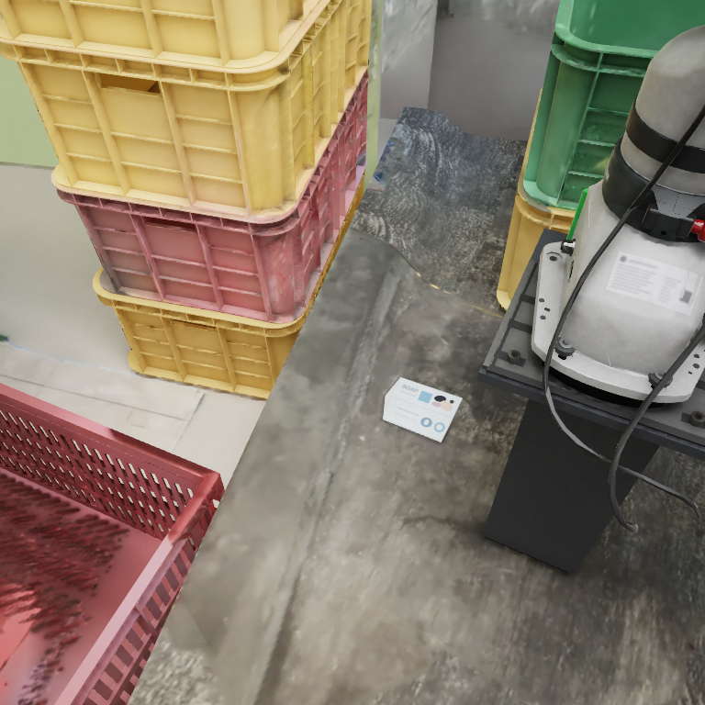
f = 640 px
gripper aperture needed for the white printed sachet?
Approximately 11.9 cm.
